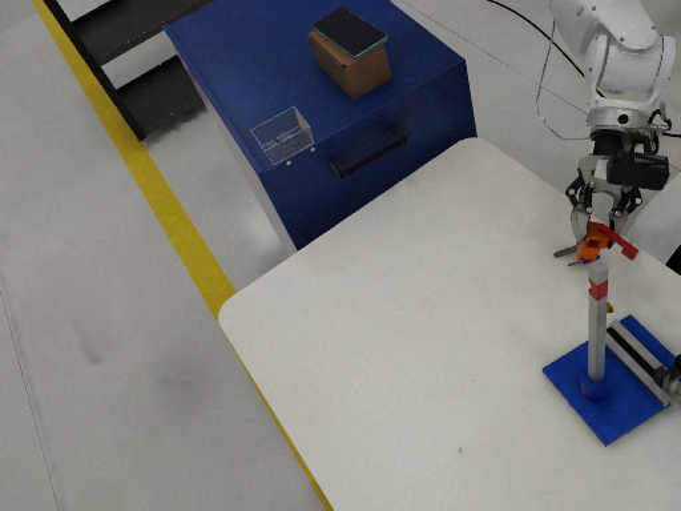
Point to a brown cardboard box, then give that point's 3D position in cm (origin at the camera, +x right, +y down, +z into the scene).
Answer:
(349, 76), at (1.5, -30.9, 114.4)

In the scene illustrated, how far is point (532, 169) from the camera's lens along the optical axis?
6.885 ft

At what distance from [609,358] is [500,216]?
1.035 feet

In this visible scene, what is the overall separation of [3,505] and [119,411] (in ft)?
1.302

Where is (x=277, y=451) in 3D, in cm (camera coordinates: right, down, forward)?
(-16.7, 51.9, 174.9)

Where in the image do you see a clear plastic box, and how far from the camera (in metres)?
(293, 132), 1.171 metres

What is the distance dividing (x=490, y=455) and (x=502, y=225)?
15.60 inches

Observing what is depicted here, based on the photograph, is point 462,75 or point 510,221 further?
point 462,75

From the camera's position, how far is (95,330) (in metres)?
2.195

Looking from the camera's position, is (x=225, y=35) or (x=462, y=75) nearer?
(x=462, y=75)

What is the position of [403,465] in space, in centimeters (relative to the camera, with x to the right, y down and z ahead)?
(8.7, 28.7, 90.6)

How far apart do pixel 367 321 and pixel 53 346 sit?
1.525 metres

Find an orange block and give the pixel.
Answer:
[596,237]

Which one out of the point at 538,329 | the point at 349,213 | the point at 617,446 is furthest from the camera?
the point at 349,213

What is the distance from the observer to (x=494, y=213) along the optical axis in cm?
112.8

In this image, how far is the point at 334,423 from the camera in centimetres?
97.3

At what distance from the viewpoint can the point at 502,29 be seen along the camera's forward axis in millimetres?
2571

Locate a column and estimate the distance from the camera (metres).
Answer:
[595, 336], 0.762 metres

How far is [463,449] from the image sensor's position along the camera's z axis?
896mm

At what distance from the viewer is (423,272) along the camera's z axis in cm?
109.5

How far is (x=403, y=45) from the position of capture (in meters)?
1.241
